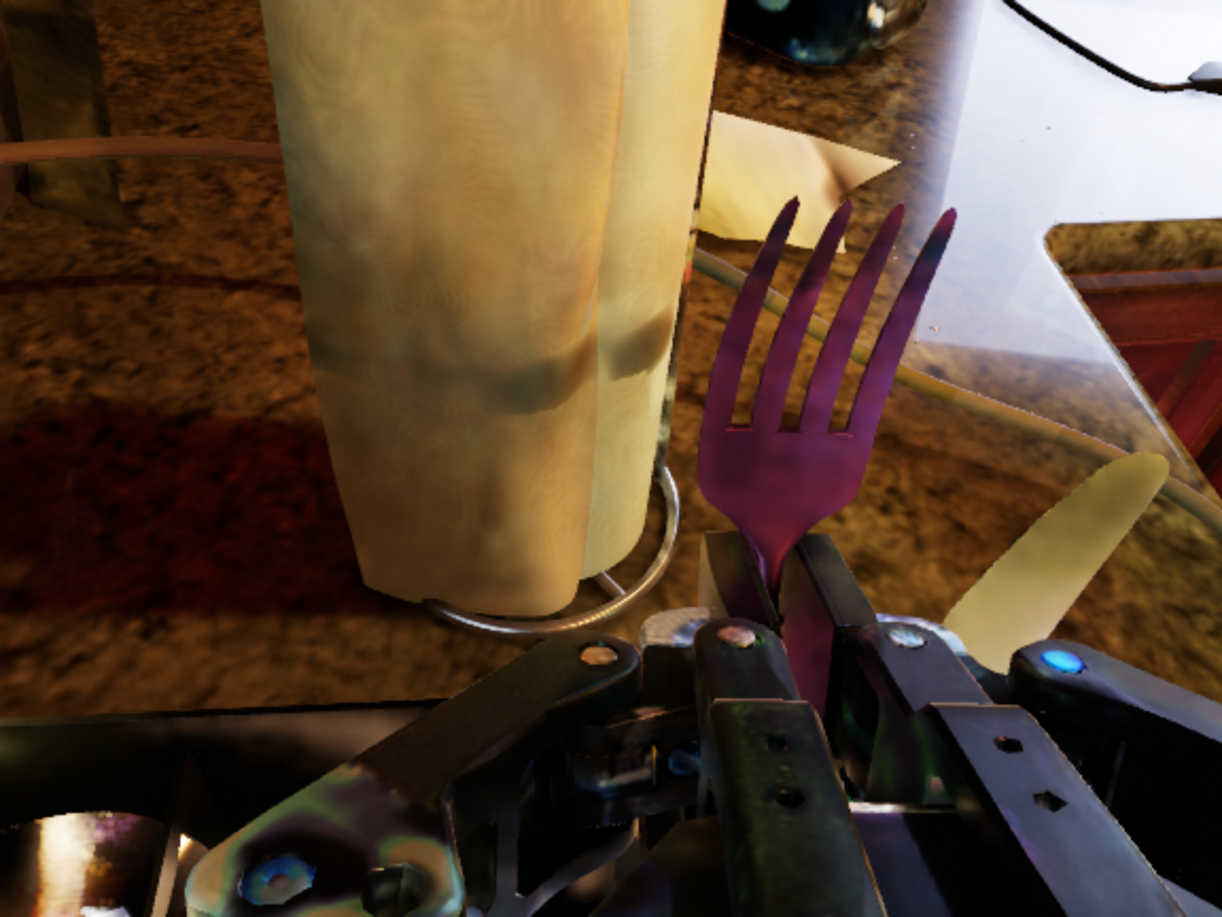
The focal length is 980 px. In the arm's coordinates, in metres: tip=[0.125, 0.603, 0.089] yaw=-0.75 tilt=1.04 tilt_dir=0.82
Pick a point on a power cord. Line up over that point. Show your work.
Power cord: at (1083, 444)
Spot straight below the gripper: (688, 834)
Gap right in the image ≈ 0.197 m
Gap up in the image ≈ 0.204 m
Image right, in the arm's axes = (cos(yaw), sin(yaw)) = (cos(-0.75), sin(-0.75)) = (0.732, -0.682)
Image up, in the arm's axes = (-sin(yaw), cos(yaw)) = (0.682, 0.732)
Move = gap right × image right + gap up × image up = 0.197 × (0.732, -0.682) + 0.204 × (0.682, 0.732) = (0.283, 0.015) m
Goal = tip + move = (0.125, 0.603) + (0.283, 0.015) = (0.408, 0.618) m
Length of the move = √(0.283² + 0.015²) = 0.283 m
Lined up before the move (within 0.02 m)? 0.283 ≥ 0.02, so no
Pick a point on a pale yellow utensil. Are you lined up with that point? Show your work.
Pale yellow utensil: at (1095, 514)
Spot straight below the gripper: (688, 834)
Gap right in the image ≈ 0.066 m
Gap up in the image ≈ 0.017 m
Image right, in the arm's axes = (cos(yaw), sin(yaw)) = (cos(-0.75), sin(-0.75)) = (0.732, -0.682)
Image up, in the arm's axes = (-sin(yaw), cos(yaw)) = (0.682, 0.732)
Move = gap right × image right + gap up × image up = 0.066 × (0.732, -0.682) + 0.017 × (0.682, 0.732) = (0.060, -0.033) m
Goal = tip + move = (0.125, 0.603) + (0.060, -0.033) = (0.185, 0.570) m
Length of the move = √(0.060² + (-0.033)²) = 0.068 m
Lined up (within 0.02 m)? 0.068 ≥ 0.02, so no
